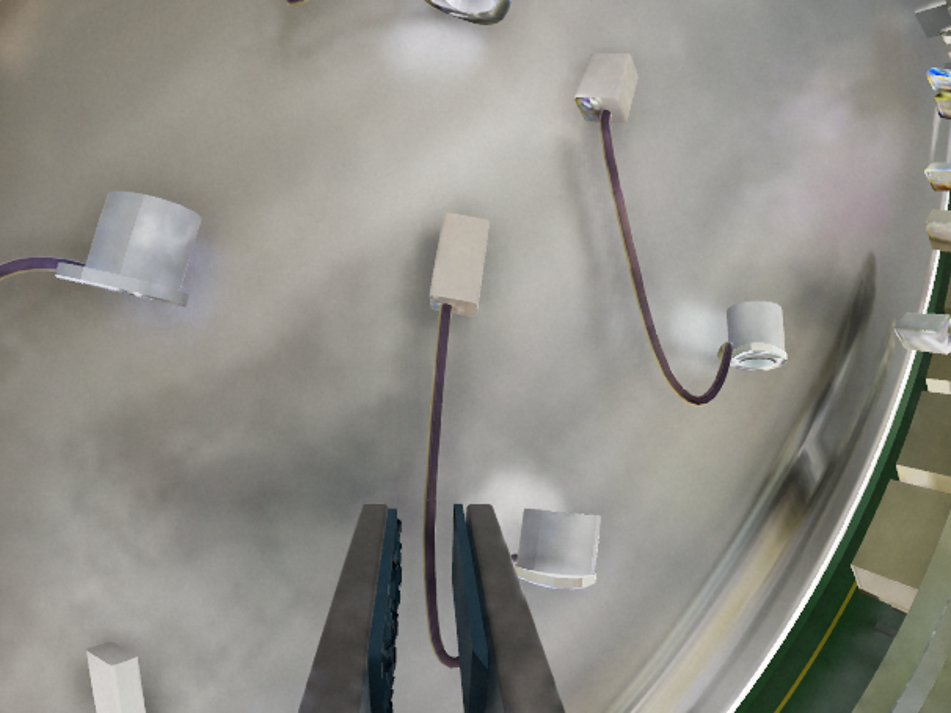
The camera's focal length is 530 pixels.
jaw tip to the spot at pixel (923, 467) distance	20.7 cm
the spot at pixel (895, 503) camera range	15.4 cm
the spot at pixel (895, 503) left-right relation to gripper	right
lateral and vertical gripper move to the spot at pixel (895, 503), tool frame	right by 19.0 cm; down by 1.2 cm
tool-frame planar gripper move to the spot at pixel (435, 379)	right by 0.2 cm; up by 3.6 cm
